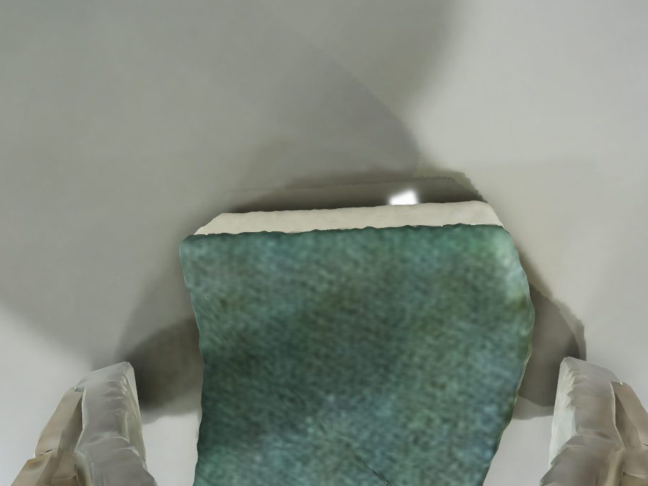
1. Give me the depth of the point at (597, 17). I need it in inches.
Around 4.8 inches
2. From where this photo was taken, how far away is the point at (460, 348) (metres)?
Around 0.118 metres
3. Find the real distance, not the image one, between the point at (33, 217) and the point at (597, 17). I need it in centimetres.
Around 14.4 centimetres
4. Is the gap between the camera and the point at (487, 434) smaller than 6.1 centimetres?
No
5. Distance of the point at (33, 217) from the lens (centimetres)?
Around 13.8 centimetres
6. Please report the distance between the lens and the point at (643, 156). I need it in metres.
Around 0.130 metres
